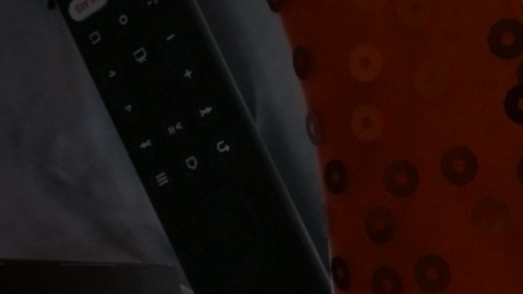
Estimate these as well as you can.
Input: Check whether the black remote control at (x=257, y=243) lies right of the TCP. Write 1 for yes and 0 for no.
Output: 0
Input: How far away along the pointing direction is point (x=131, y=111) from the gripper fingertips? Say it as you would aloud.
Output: nine centimetres
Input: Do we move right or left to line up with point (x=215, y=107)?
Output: left
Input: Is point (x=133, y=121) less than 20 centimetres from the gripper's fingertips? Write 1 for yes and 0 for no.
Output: 1
